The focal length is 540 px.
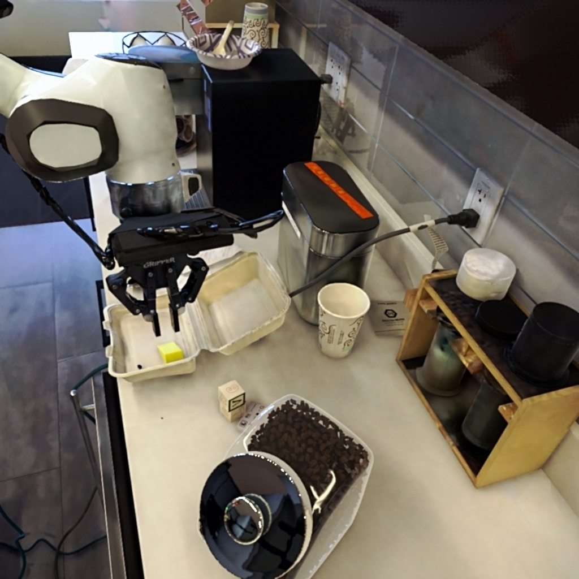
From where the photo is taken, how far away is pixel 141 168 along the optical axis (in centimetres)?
60.2

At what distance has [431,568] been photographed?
0.697 meters

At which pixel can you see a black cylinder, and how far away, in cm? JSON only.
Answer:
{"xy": [554, 337], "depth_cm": 64.6}

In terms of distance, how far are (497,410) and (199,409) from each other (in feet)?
1.463

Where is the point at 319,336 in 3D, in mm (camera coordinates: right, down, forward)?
(54, 83, 957)

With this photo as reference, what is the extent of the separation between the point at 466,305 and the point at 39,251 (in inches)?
86.79

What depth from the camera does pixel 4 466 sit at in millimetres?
1670

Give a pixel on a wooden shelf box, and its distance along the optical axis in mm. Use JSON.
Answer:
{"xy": [551, 413], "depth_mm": 697}

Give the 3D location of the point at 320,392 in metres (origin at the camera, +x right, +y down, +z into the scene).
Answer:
(0.052, 0.173, 0.899)

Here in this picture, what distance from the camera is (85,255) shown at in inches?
97.81

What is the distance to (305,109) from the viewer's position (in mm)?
1120

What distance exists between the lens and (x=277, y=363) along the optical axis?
3.079 feet

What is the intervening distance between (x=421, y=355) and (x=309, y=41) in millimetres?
941

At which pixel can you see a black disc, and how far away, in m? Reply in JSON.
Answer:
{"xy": [492, 311], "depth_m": 0.770}

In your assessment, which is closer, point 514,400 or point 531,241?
point 514,400

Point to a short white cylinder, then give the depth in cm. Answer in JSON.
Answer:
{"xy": [480, 270], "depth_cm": 79.5}

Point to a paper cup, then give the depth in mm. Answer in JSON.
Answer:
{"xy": [344, 302], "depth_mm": 962}

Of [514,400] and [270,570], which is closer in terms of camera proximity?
[270,570]

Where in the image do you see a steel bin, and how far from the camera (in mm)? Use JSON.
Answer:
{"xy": [307, 229], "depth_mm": 922}

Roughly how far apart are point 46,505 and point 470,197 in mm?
1466

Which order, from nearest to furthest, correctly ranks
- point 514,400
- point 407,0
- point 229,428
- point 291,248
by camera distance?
1. point 407,0
2. point 514,400
3. point 229,428
4. point 291,248

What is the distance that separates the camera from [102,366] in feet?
2.980

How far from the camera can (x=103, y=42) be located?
2.131 m
